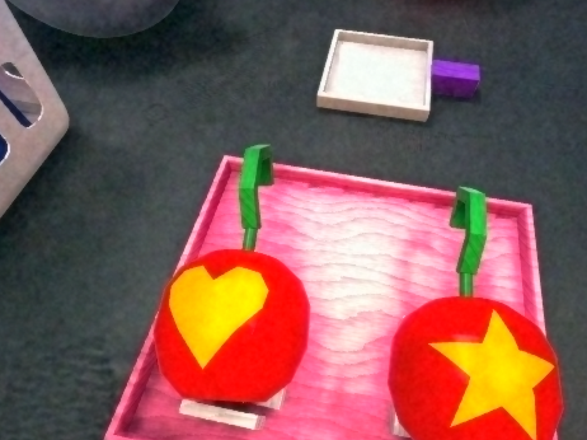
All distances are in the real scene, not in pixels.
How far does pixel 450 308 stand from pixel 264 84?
0.178 m

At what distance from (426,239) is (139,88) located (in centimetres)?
19.0

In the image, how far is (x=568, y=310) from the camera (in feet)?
0.439

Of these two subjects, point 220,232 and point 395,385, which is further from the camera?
point 220,232

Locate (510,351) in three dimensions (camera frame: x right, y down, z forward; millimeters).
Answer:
(53, 32, 77)

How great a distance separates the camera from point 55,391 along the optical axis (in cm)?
13.2

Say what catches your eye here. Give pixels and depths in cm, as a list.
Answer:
- star apple (506, 371): 7.5 cm
- white basket (0, 191): 16.4 cm
- dish (374, 80): 21.2 cm

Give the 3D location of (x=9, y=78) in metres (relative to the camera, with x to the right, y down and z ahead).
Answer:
(-0.143, -0.071, 0.194)

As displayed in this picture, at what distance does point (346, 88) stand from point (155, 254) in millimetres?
142

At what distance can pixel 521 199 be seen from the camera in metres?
0.165

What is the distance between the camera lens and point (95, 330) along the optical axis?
14.4 cm

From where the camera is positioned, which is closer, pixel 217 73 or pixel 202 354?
pixel 202 354

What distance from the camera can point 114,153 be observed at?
0.641 ft

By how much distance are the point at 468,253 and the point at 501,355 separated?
40 millimetres

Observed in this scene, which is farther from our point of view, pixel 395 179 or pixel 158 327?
pixel 395 179

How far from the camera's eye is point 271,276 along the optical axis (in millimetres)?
97

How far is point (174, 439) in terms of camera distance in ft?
0.378

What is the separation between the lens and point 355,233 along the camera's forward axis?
15.4 centimetres
